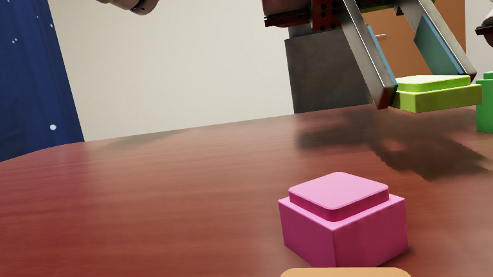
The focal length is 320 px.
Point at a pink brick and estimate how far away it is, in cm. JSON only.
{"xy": [349, 236], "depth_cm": 9.8}
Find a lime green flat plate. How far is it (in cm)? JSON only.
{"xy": [421, 93], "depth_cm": 15.5}
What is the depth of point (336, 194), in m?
0.108
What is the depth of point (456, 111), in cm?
32.0
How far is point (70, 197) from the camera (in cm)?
23.9
